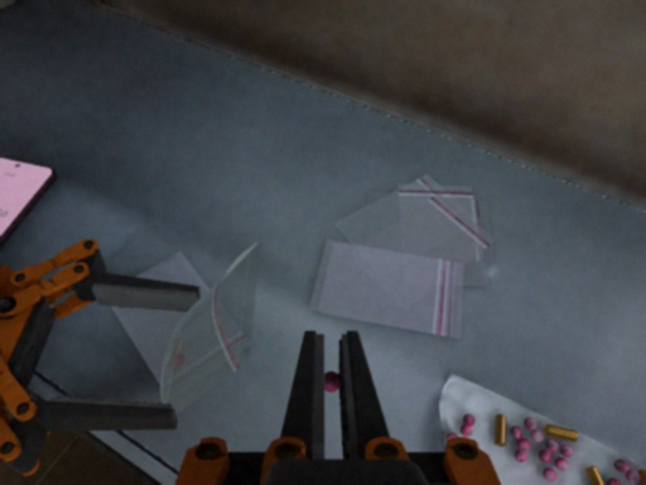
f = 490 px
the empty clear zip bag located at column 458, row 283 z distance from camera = 39.1 cm
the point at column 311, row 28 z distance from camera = 74.0 cm
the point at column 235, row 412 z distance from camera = 33.6 cm
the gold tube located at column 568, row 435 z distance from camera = 31.9 cm
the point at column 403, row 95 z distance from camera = 74.0 cm
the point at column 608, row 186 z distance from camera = 67.1 cm
